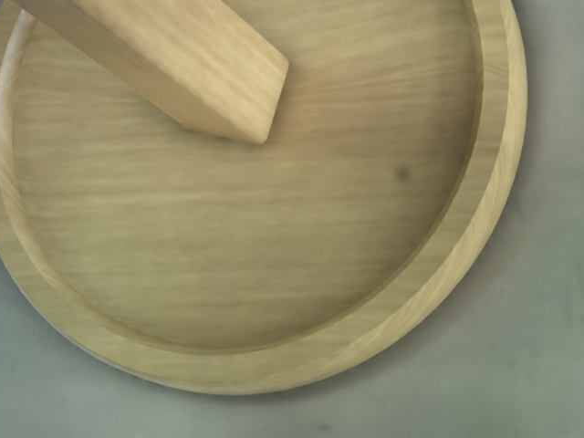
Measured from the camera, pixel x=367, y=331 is 54cm away.
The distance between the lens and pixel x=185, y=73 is 51cm.
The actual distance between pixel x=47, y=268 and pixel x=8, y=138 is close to 3cm.
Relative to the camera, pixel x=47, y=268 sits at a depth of 57cm.
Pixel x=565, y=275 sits 54cm from the camera.
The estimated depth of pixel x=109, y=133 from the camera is 57cm.
